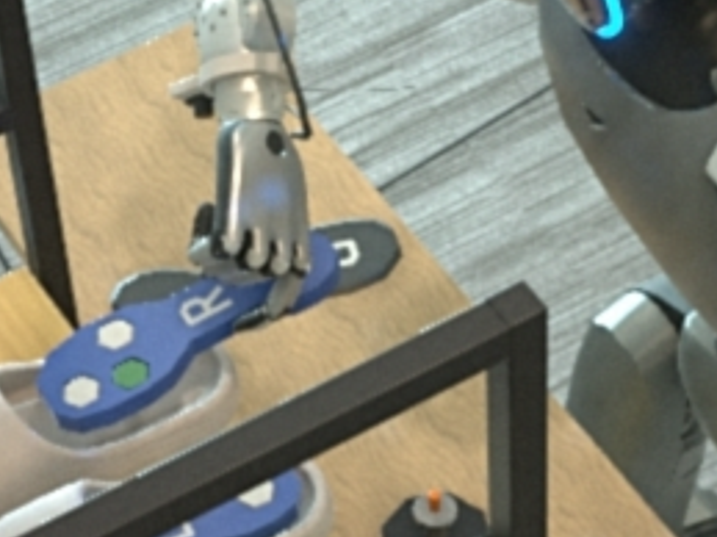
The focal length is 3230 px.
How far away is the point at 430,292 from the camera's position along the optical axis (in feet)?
7.458

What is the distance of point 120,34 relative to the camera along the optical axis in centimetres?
354.2

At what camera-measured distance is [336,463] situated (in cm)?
217.8

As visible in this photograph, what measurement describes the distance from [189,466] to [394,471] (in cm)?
77.1

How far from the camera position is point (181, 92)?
2.055 m

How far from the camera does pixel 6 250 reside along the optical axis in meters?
3.344

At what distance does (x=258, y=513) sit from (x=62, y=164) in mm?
463

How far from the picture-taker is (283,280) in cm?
202.5

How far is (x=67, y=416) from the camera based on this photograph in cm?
201.6

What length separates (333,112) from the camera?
345.2 centimetres

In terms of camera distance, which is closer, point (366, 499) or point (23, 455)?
point (23, 455)

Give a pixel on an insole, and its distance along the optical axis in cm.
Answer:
[203,328], 204.4 cm

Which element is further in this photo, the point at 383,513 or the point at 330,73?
the point at 330,73

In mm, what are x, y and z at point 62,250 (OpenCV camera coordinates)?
(-199, -12, 2172)

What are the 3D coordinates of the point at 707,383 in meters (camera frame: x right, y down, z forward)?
(0.242, 0.080, 2.239)

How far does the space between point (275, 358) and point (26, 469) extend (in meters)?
0.285

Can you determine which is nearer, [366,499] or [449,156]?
[366,499]

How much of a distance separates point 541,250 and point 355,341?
3.561 feet
